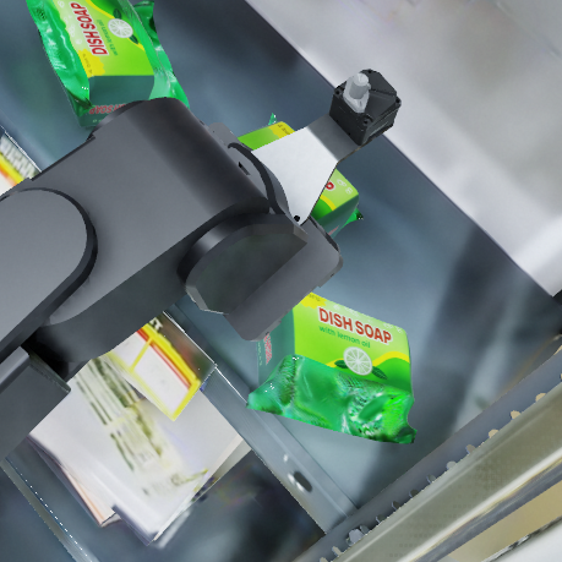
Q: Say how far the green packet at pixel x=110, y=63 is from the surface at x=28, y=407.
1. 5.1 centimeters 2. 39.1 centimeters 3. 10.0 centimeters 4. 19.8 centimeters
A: 2. 39.1 centimeters
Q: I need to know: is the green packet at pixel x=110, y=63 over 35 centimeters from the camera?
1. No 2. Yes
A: 2. Yes
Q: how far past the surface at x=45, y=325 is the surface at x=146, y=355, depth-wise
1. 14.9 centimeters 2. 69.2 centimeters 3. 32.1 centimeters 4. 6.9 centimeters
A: 3. 32.1 centimeters
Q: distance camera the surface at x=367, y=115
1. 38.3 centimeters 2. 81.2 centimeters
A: 1. 38.3 centimeters
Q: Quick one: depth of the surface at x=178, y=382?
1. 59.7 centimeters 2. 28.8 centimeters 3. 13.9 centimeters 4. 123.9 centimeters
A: 1. 59.7 centimeters
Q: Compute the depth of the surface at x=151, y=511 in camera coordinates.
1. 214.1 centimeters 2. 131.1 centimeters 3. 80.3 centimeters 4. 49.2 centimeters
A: 3. 80.3 centimeters
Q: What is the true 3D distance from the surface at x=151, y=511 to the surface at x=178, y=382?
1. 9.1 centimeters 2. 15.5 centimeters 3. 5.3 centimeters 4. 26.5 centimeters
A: 4. 26.5 centimeters
